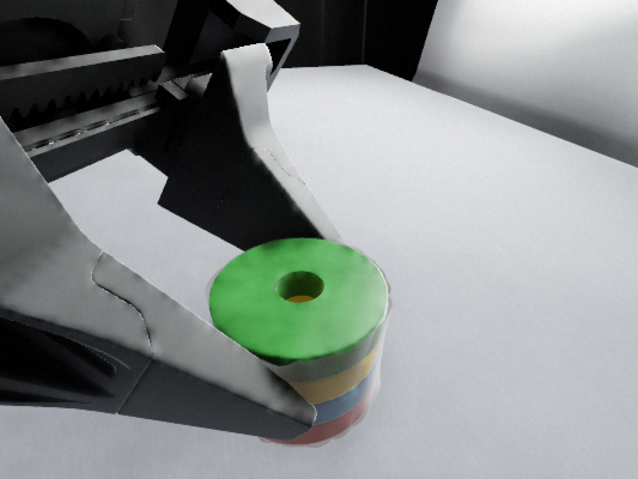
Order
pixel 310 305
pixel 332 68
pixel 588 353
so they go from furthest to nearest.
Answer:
pixel 332 68, pixel 588 353, pixel 310 305

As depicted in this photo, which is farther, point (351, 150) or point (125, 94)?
point (351, 150)

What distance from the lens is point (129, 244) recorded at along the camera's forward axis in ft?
0.779

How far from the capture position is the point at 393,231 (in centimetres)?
25.0

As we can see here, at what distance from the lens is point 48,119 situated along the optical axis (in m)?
0.086

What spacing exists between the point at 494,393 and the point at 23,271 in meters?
0.158

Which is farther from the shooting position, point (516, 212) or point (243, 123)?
point (516, 212)

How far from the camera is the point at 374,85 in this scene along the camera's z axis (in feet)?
2.120

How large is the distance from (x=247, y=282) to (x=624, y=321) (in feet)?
0.638

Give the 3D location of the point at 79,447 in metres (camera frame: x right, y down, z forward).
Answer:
(-0.083, 0.072, 0.134)

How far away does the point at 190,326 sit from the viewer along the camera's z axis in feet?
0.220

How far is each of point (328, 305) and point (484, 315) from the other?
13.1cm

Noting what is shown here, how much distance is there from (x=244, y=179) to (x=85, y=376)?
62mm

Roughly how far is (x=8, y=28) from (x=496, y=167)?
35.2 centimetres

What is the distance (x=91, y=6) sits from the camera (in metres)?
0.088

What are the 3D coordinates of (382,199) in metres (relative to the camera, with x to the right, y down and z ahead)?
(0.050, -0.032, 0.289)

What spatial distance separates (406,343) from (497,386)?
4.1 cm

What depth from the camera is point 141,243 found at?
23.8 centimetres

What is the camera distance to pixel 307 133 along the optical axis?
0.423m

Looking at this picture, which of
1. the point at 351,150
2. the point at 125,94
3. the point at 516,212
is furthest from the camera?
the point at 351,150

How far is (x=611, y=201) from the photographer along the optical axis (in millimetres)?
286

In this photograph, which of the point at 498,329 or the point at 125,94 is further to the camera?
the point at 498,329

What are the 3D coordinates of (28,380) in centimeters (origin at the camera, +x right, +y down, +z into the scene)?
(-5.2, 2.5, 7.0)
